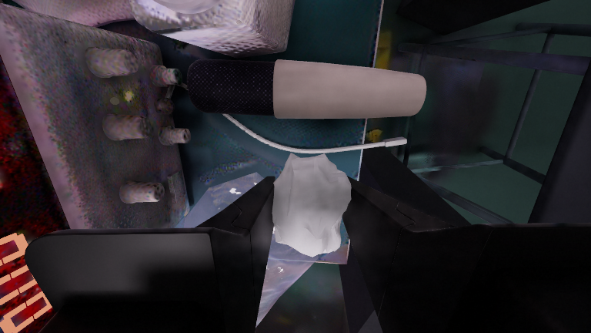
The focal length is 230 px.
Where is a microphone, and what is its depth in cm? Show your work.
Location: (242, 84)
Opposite edges: (187, 88), (426, 90)
Size in the image = √((426 − 187)² + (90 − 88)²) = 239 px
Real size ≈ 13.7 cm
Depth = focal length × real size / size in the image = 230 × 13.7 / 239 = 13.2 cm
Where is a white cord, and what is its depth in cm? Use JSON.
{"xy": [404, 140], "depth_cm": 16.5}
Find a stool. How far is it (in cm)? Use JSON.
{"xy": [563, 196], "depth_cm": 31.5}
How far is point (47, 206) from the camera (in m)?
0.084
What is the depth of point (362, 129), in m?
0.168
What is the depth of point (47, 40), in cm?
8.4
